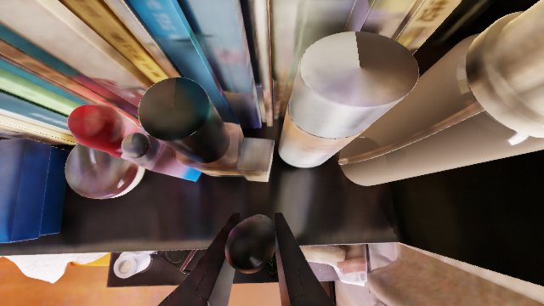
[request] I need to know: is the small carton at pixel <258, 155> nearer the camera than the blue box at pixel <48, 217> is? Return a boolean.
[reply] True
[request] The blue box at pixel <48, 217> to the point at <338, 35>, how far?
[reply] 0.220 metres.
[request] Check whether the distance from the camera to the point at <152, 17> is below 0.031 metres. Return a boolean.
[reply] False
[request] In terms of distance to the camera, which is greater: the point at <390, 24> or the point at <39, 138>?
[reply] The point at <39, 138>.
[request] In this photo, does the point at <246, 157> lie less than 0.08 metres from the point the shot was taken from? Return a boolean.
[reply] False
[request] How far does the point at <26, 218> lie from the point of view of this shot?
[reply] 0.140 metres.
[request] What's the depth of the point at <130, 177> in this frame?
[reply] 0.151 metres.
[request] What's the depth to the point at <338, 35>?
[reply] 0.074 metres.
